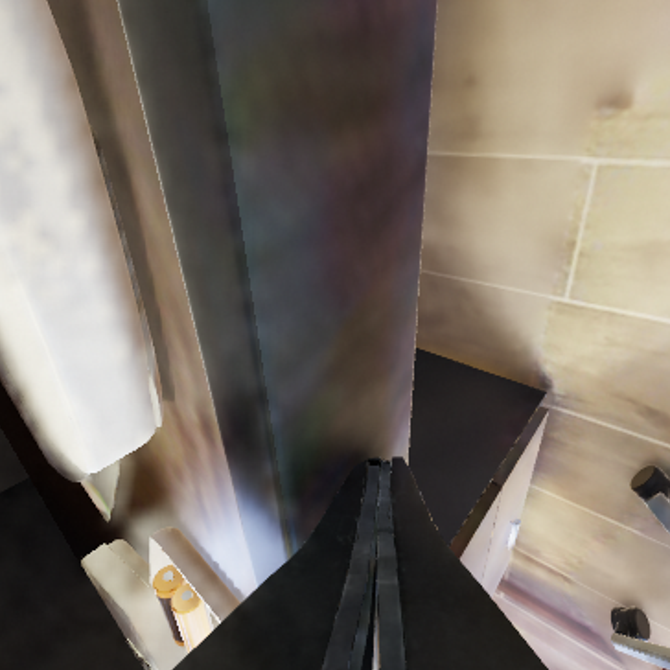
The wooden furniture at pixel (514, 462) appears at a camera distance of 561 millimetres.
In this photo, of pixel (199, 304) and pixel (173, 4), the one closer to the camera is pixel (173, 4).
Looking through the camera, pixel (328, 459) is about 82 millimetres away.
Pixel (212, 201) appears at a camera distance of 53 millimetres.
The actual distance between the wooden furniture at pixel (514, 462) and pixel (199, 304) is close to 595 millimetres.
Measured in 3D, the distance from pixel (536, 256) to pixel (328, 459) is 645 millimetres.
